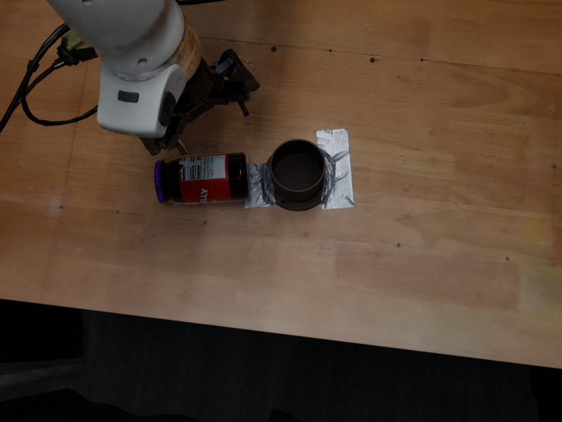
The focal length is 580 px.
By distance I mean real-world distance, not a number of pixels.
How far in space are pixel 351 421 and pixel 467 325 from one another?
2.948ft

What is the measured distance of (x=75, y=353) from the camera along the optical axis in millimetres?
1556

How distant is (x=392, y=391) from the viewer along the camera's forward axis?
1.630m

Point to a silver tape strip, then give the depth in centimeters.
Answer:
(337,177), 88.1 centimeters

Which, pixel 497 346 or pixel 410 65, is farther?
pixel 410 65

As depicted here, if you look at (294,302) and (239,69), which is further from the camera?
(294,302)

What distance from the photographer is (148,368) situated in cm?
166.5

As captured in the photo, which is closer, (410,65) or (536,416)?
(410,65)

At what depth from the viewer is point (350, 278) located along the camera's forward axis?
0.847 metres

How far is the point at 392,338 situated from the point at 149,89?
0.505 meters

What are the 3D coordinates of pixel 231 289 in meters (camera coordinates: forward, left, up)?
(0.849, 0.073, -0.115)

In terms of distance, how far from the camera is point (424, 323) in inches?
32.65

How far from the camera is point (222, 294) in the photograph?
848 mm

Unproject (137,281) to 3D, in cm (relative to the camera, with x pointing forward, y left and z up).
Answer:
(85.6, 21.2, -10.4)

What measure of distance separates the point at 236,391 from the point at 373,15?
1125mm

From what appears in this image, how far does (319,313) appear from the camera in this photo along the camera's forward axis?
83.7 cm

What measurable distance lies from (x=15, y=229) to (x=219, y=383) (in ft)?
3.045

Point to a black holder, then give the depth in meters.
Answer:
[298, 171], 0.881 meters

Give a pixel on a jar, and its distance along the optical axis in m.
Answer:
(193, 184), 0.816 m

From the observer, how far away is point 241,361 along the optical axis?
1.661 meters
